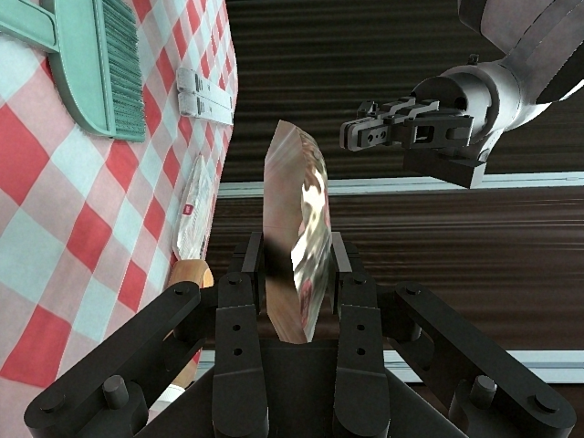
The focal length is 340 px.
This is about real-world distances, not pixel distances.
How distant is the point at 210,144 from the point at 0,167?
0.404 m

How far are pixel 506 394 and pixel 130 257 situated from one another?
0.989 ft

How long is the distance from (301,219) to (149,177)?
0.277m

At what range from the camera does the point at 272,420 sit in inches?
3.08

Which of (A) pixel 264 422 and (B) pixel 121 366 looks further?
(B) pixel 121 366

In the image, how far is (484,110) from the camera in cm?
34.4

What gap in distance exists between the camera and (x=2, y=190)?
0.594ft

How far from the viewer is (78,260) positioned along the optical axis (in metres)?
0.239

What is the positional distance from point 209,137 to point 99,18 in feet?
1.040

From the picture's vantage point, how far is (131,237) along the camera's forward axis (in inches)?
12.28

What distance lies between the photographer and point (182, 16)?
457 mm

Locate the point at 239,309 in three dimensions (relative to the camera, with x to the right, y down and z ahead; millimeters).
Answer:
(-16, 28, 105)

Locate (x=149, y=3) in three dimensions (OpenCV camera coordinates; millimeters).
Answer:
(-152, -230, 358)

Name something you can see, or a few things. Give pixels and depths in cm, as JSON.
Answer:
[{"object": "green brush", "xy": [81, 44], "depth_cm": 23.7}, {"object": "long white holder", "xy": [219, 103], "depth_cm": 58.3}, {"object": "white packet", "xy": [194, 206], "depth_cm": 44.1}, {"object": "shiny snack bag", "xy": [286, 238], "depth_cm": 12.8}]

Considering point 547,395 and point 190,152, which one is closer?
point 547,395

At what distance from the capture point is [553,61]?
34.2cm

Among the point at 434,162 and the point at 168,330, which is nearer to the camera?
the point at 168,330

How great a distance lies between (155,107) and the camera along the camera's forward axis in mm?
362
